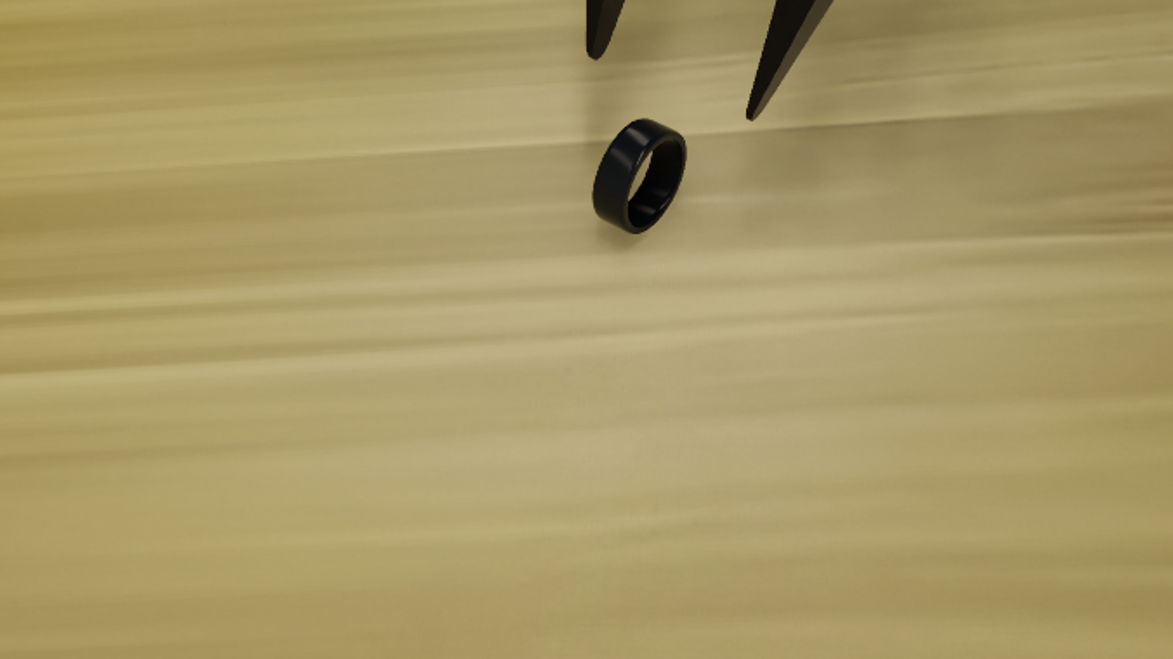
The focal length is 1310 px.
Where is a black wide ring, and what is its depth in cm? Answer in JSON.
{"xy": [668, 156], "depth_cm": 27.6}
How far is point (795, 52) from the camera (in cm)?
24.5
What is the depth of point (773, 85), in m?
0.246
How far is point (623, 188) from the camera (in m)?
0.259
